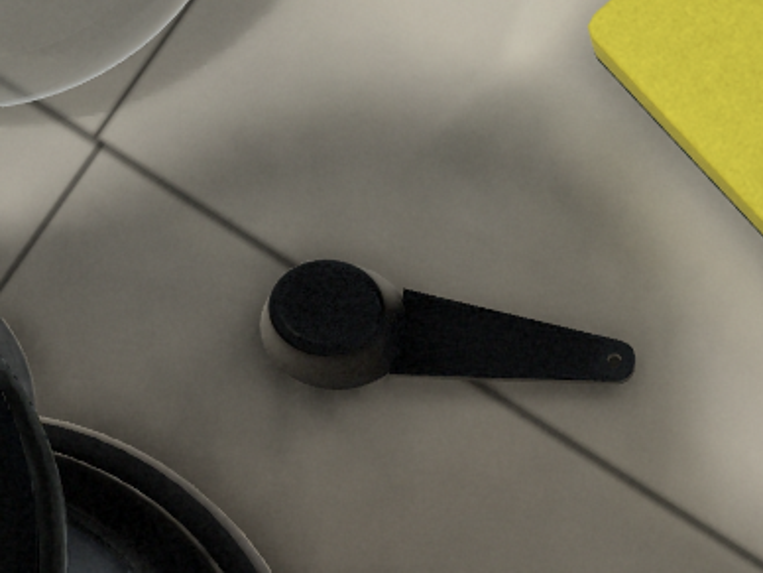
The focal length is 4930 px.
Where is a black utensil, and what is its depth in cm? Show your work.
Pixel: (333, 343)
Opposite edges: (259, 324), (560, 324)
Apparent span = 560 - 259 = 301 px
Real span ≈ 8.0 cm
Distance from the camera = focal length * real span / apparent span = 4930 * 8.0 / 301 = 131.0 cm
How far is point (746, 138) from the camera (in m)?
1.306
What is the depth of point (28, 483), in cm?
101.9
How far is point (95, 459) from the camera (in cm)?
130.2
